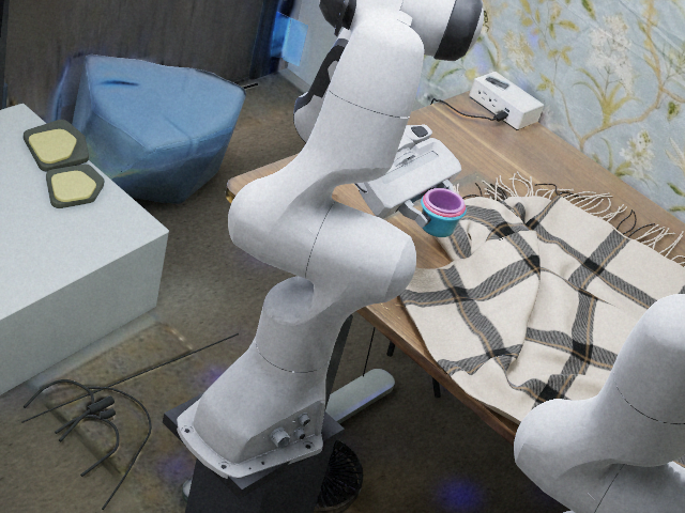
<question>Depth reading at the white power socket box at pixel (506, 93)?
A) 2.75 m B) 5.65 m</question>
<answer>A)</answer>
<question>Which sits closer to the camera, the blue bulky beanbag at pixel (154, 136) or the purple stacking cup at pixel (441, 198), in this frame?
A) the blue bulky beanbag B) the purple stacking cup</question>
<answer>B)</answer>
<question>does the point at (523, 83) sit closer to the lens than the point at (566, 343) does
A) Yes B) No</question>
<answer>B)</answer>
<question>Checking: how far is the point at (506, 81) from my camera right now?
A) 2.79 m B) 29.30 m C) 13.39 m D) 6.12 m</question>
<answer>A)</answer>
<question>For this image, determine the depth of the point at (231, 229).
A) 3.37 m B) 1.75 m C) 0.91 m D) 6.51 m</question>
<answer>B)</answer>
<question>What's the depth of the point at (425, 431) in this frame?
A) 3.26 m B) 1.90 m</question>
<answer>A)</answer>
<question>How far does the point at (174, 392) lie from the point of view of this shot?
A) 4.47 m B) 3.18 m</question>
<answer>B)</answer>
